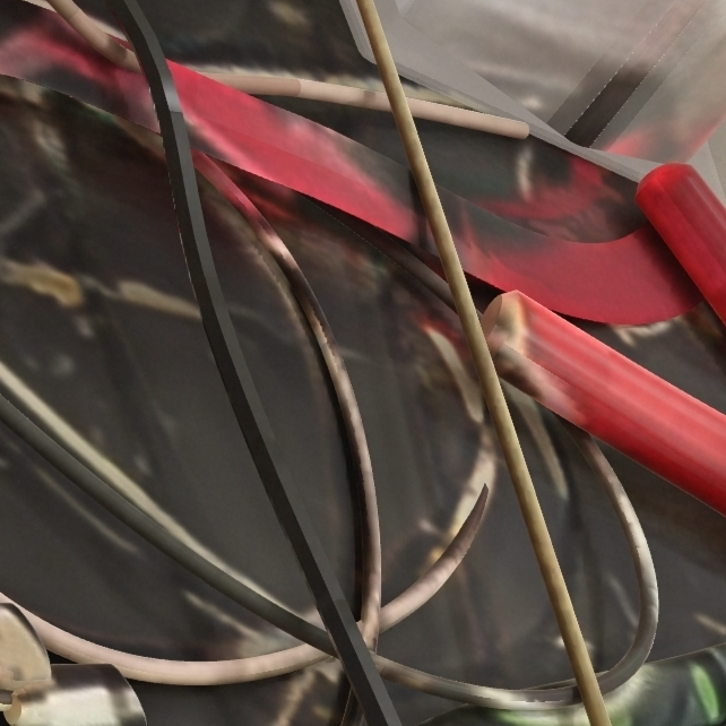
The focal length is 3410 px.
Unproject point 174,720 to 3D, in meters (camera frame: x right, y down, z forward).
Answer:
(-0.030, 0.057, 0.547)

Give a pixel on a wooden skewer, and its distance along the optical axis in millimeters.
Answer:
(484, 365), 623 millimeters

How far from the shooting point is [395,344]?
0.644m

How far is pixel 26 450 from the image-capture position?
571 millimetres

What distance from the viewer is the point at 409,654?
0.588 m

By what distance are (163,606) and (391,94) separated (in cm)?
15.0

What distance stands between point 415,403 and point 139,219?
62mm

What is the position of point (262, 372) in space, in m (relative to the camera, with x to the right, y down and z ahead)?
(-0.018, 0.002, 0.618)

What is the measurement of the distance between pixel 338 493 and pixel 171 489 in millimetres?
36

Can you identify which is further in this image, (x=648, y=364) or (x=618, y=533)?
(x=648, y=364)

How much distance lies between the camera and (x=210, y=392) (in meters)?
0.606

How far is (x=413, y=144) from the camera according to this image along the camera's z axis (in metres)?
0.664

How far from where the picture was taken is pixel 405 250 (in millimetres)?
655

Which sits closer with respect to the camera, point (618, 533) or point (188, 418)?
point (188, 418)

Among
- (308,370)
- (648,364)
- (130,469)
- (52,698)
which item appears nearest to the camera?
(52,698)

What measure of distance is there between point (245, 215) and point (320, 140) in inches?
0.81

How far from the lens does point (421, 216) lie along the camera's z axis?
2.150ft

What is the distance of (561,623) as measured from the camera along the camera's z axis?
58.2 cm

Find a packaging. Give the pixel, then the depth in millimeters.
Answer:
[588,122], 713 millimeters
